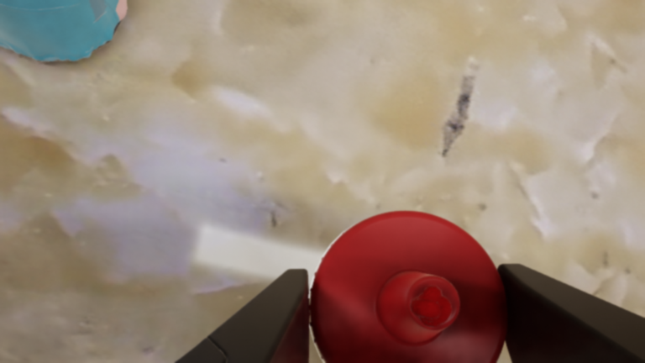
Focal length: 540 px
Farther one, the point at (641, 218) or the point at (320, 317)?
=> the point at (641, 218)
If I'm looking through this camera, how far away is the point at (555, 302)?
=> ~0.085 m
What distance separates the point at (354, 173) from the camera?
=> ~0.191 m
